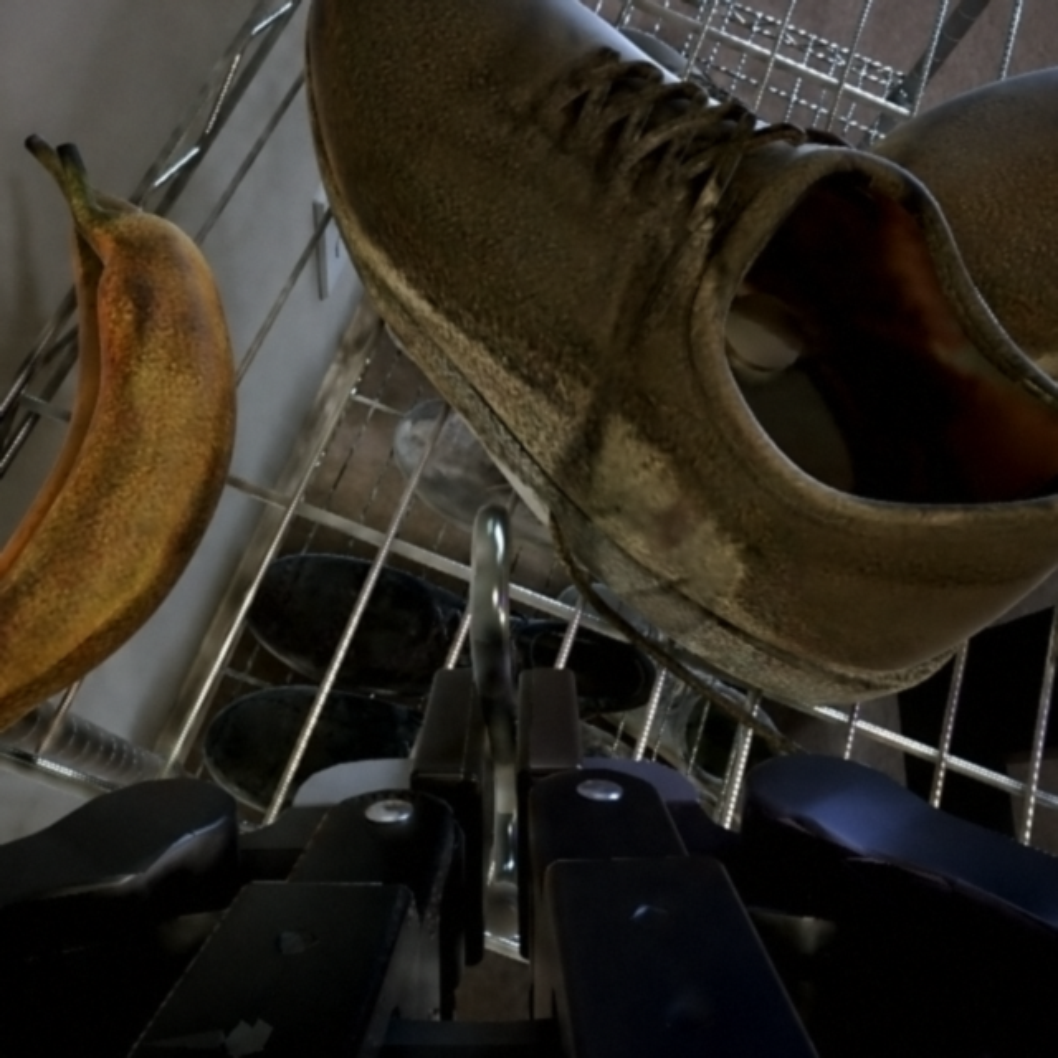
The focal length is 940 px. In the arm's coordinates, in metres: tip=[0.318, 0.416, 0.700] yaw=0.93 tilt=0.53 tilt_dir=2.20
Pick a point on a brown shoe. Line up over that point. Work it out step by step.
Brown shoe: at (557, 228)
Where the gripper would land: (381, 834)
Error right in the image ~ 0.023 m
Error up in the image ~ 0.133 m
Image right, in the arm's axes = (cos(yaw), sin(yaw)) = (cos(0.93), sin(0.93)) = (0.598, 0.802)
Image up, in the arm's axes = (-sin(yaw), cos(yaw)) = (-0.802, 0.598)
Move = error right * image right + error up * image up = 0.023 * (0.598, 0.802) + 0.133 * (-0.802, 0.598) = (-0.093, 0.098) m
New position = tip + move = (0.318, 0.416) + (-0.093, 0.098) = (0.225, 0.514) m
Length of the move = sqrt((-0.093)**2 + 0.098**2) = 0.135 m
Lined up to begin with (within 0.02 m)? 0.135 >= 0.02, so no
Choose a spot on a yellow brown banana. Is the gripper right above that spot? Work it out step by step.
Yellow brown banana: at (136, 455)
Where the gripper would land: (381, 834)
Error right in the image ~ -0.073 m
Error up in the image ~ 0.070 m
Image right, in the arm's axes = (cos(yaw), sin(yaw)) = (cos(0.93), sin(0.93)) = (0.598, 0.802)
Image up, in the arm's axes = (-sin(yaw), cos(yaw)) = (-0.802, 0.598)
Move = error right * image right + error up * image up = -0.073 * (0.598, 0.802) + 0.070 * (-0.802, 0.598) = (-0.100, -0.017) m
New position = tip + move = (0.318, 0.416) + (-0.100, -0.017) = (0.218, 0.399) m
Length of the move = sqrt((-0.100)**2 + (-0.017)**2) = 0.101 m
Lined up (within 0.02 m)? 0.101 >= 0.02, so no
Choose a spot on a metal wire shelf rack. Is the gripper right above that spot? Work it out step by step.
Metal wire shelf rack: at (70, 743)
Where the gripper would land: (381, 834)
Error right in the image ~ -0.142 m
Error up in the image ~ 0.029 m
Image right, in the arm's axes = (cos(yaw), sin(yaw)) = (cos(0.93), sin(0.93)) = (0.598, 0.802)
Image up, in the arm's axes = (-sin(yaw), cos(yaw)) = (-0.802, 0.598)
Move = error right * image right + error up * image up = -0.142 * (0.598, 0.802) + 0.029 * (-0.802, 0.598) = (-0.108, -0.097) m
New position = tip + move = (0.318, 0.416) + (-0.108, -0.097) = (0.210, 0.319) m
Length of the move = sqrt((-0.108)**2 + (-0.097)**2) = 0.145 m
Lined up (within 0.02 m)? 0.145 >= 0.02, so no
